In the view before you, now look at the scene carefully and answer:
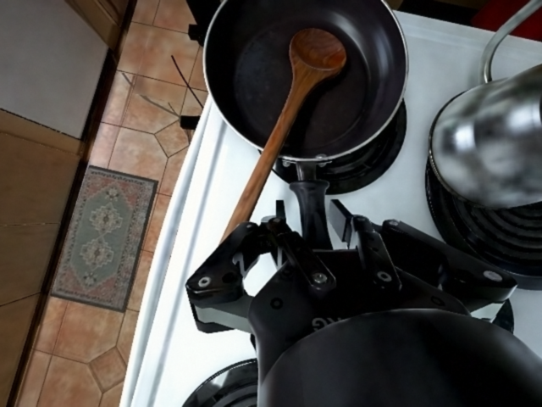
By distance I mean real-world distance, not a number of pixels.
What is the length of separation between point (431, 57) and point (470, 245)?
0.239 m

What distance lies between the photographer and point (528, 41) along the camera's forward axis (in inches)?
8.91

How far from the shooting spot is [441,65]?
0.759 feet

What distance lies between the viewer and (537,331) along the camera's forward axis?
212 millimetres

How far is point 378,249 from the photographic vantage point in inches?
3.48

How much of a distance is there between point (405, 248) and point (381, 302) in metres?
0.066

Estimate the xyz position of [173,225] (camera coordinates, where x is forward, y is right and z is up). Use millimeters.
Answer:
(291, -156, -36)

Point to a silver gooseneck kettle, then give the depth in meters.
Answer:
(476, 132), 0.174 meters

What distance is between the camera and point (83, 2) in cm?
93.2

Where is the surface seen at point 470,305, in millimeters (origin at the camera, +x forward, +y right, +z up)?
(74, 81, -42)

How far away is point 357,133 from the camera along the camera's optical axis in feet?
0.659

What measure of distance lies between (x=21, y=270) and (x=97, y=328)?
1.624ft

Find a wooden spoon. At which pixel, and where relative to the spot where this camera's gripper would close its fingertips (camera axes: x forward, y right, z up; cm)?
(310, 70), offset (1.8, 0.8, 14.3)

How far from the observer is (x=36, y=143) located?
885mm

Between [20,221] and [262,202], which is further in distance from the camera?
[20,221]

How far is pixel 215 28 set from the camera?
18.5 cm

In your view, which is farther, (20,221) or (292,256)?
(20,221)

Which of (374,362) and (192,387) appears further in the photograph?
(192,387)

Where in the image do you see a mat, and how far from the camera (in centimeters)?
[100,281], 109.0 centimeters

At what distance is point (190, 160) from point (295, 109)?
0.639 feet
